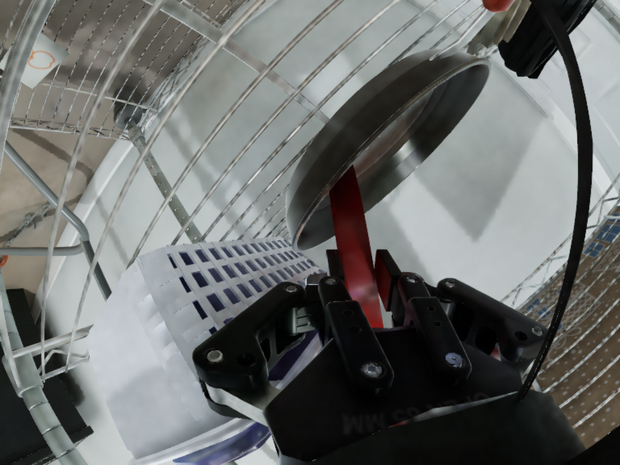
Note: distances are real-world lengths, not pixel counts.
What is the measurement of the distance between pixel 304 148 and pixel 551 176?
62.1cm

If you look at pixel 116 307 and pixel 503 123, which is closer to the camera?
pixel 116 307

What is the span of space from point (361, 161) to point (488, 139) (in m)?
0.41

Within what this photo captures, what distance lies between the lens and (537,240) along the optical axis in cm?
47.4

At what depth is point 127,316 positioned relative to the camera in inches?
5.51

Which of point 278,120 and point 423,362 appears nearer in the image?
point 423,362

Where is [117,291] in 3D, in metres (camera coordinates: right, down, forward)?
(-0.122, 0.037, 0.146)

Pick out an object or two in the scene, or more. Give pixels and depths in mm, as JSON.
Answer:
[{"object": "pole stand", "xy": [77, 222], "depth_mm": 559}, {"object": "wire rack", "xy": [128, 110], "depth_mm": 551}]

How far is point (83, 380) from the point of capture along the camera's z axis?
780mm

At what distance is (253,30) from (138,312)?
0.81 metres

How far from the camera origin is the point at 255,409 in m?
0.07

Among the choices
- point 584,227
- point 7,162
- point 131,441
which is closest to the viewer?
point 584,227

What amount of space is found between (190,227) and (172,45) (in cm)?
57.6

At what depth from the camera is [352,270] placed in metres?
0.16

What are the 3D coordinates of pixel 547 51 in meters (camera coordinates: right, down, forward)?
(0.256, -0.195, 0.178)

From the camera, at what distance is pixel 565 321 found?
223 mm

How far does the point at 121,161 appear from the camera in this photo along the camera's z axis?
746 millimetres

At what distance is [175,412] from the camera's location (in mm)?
121
